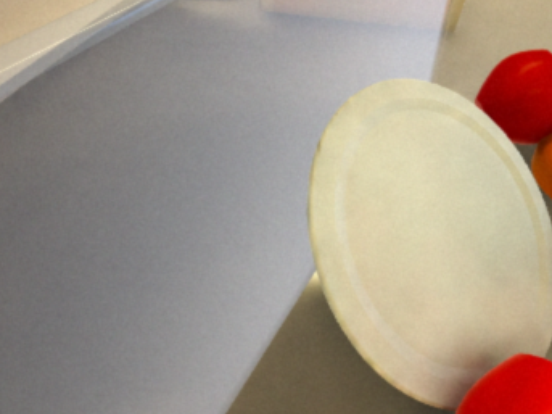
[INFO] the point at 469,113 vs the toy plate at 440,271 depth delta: 0.03 meters
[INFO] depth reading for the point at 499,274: 0.14 meters
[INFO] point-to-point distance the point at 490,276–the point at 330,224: 0.07 meters
